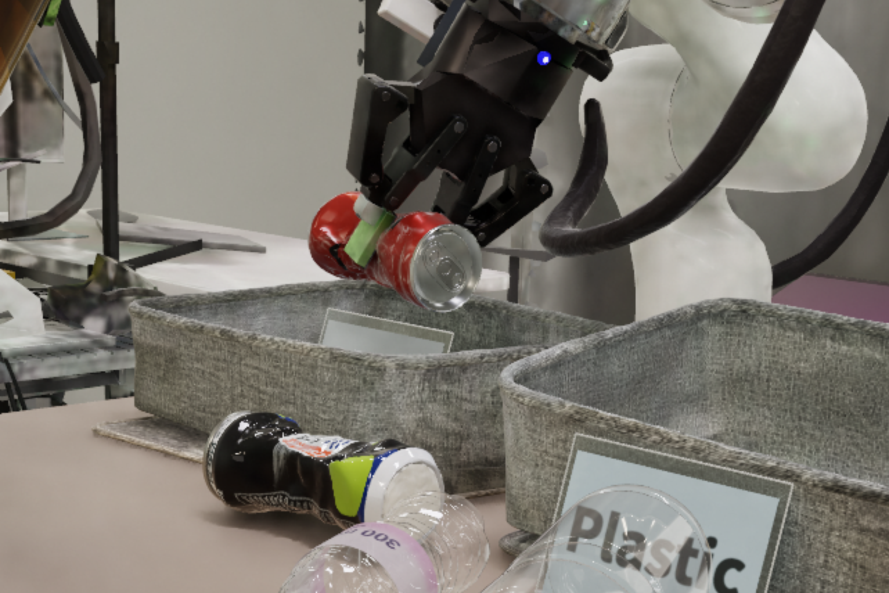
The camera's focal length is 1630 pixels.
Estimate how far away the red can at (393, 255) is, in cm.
99.0
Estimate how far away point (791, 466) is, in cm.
70.7
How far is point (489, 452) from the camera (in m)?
0.952
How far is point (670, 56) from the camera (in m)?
1.291
